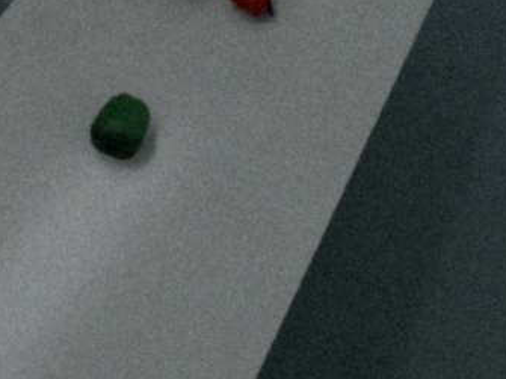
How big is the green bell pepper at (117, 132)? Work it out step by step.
Actual span ≈ 8.9 cm
Edge pixels: (107, 154), (135, 98)
Apparent span = √((135 - 107)² + (154 - 98)²) = 63 px
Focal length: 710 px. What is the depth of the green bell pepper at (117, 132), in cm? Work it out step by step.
Distance = focal length · actual span / apparent span = 710 · 8.9 / 63 = 100.3 cm
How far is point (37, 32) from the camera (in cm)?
110.3
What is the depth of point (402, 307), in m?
1.854
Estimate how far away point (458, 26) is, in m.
2.288
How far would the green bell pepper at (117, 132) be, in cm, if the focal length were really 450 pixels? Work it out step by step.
Distance = focal length · actual span / apparent span = 450 · 8.9 / 63 = 63.6 cm
